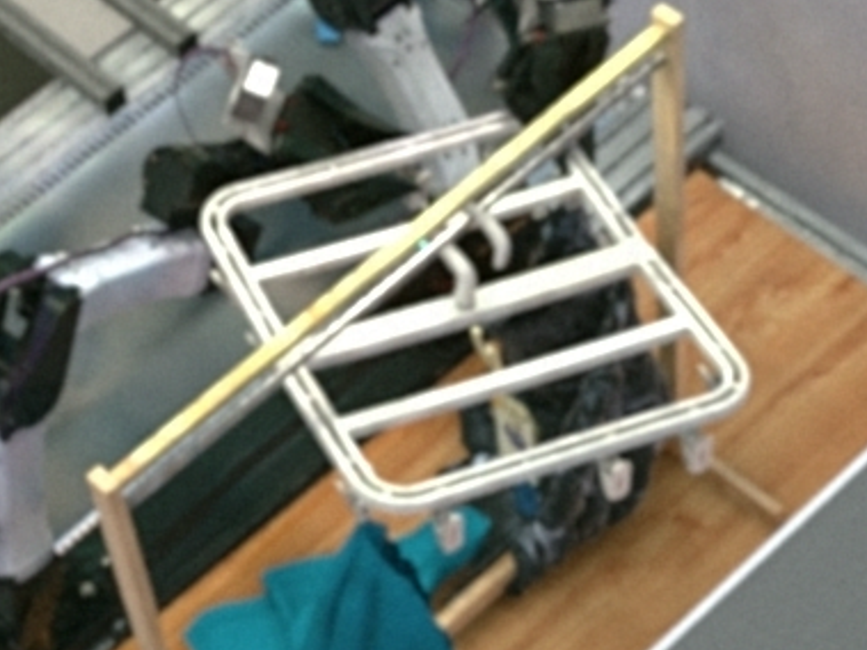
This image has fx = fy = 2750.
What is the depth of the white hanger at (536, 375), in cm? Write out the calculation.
Real size ≈ 33.0 cm
Opposite edges: (354, 517), (670, 272)
Size in the image = √((670 - 354)² + (517 - 272)²) = 400 px
Distance from the camera = focal length · real size / size in the image = 2750 · 33.0 / 400 = 226.9 cm
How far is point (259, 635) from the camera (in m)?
2.575
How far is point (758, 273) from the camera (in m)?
2.736
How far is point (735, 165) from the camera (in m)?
2.870
